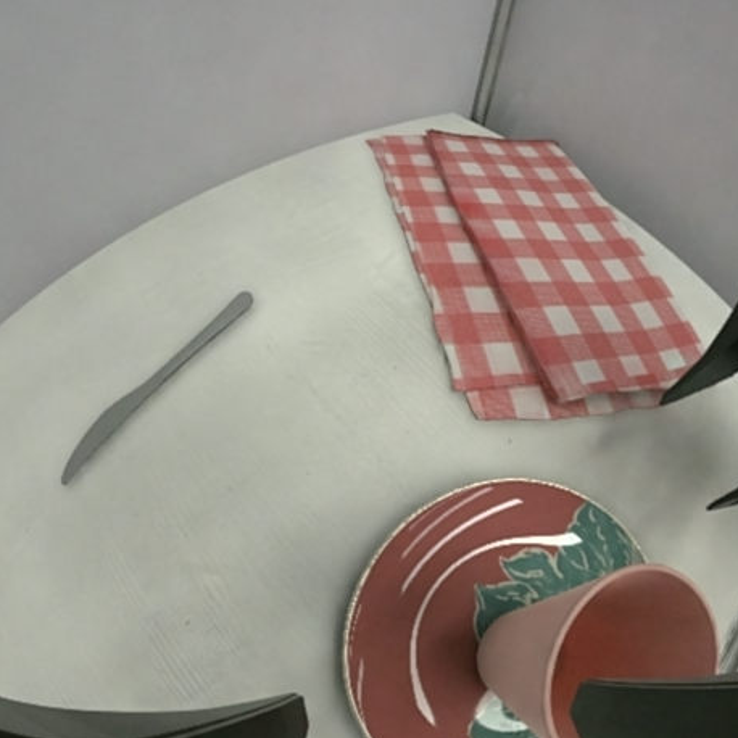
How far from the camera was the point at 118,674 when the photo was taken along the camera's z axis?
0.604 ft

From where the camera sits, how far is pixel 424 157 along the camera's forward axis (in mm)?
504

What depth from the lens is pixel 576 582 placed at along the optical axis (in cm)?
22.4

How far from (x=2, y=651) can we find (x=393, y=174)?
623mm

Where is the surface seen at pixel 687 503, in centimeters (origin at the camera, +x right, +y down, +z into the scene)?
(26.9, 10.5, 26.1)

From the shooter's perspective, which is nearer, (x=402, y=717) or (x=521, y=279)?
(x=402, y=717)

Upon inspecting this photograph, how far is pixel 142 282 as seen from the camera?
1.212 ft

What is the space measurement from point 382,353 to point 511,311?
4.75 inches

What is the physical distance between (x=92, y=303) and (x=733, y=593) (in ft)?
2.177

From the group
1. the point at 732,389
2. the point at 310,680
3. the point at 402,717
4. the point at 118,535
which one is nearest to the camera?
the point at 402,717

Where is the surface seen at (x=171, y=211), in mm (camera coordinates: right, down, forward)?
(-236, -193, 435)

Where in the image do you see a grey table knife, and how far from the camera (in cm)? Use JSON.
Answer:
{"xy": [228, 313], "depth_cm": 33.9}

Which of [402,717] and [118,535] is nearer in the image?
[402,717]

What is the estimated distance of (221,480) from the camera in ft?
0.870

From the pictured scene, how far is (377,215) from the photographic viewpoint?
1.408ft

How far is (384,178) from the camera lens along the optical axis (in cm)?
46.9

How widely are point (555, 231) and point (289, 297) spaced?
30.5cm

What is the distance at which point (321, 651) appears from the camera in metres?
0.206
